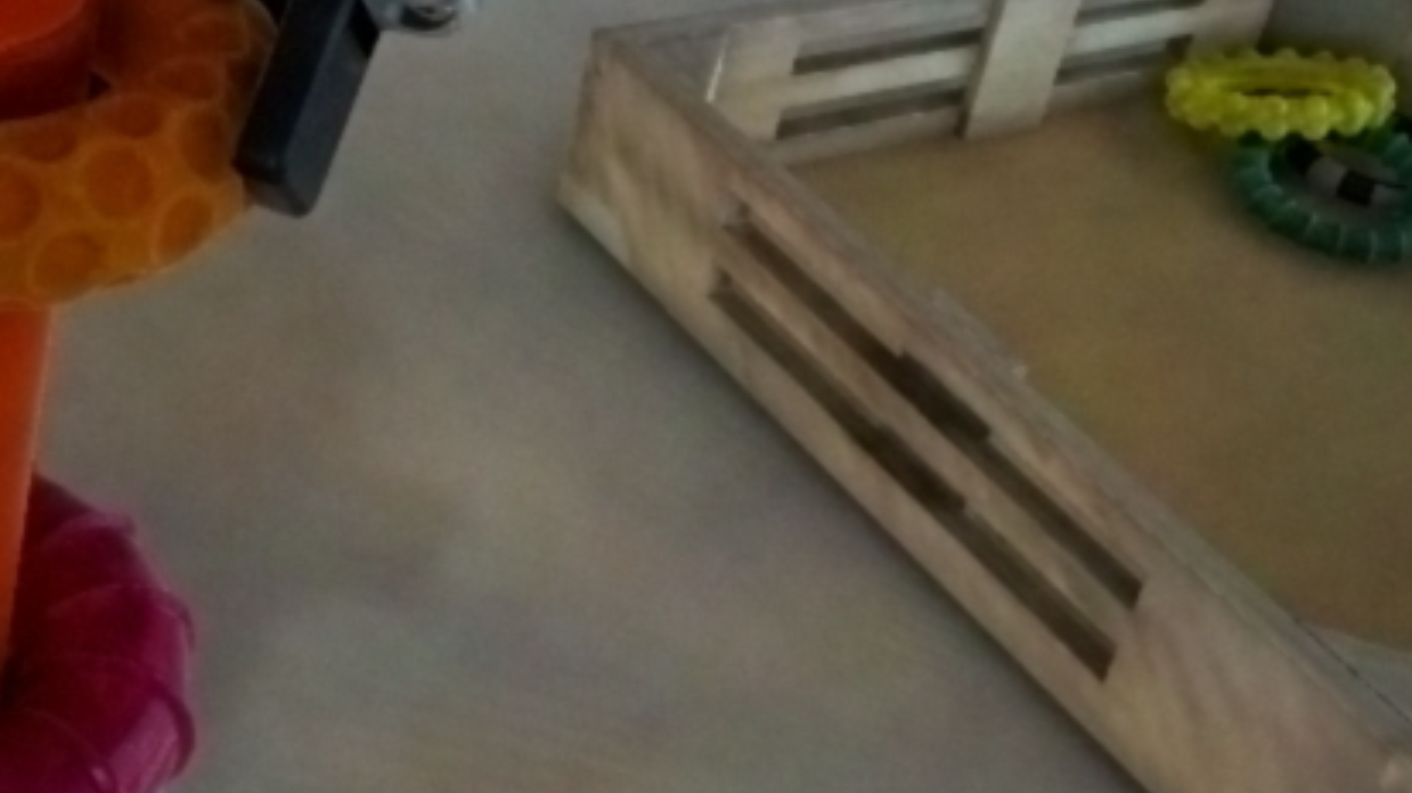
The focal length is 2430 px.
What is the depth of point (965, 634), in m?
0.537
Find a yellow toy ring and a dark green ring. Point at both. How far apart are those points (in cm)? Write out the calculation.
Yellow toy ring: at (1218, 76), depth ≈ 76.2 cm
Dark green ring: at (1246, 179), depth ≈ 71.3 cm
Gap across the image ≈ 3.4 cm
Depth gap = 76.2 - 71.3 = 4.9 cm
Distance = sqrt(gap across the image^2 + depth gap^2) = sqrt(3.4^2 + 4.9^2) = 6.0 cm
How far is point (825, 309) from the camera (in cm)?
57.1
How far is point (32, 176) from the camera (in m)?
0.276
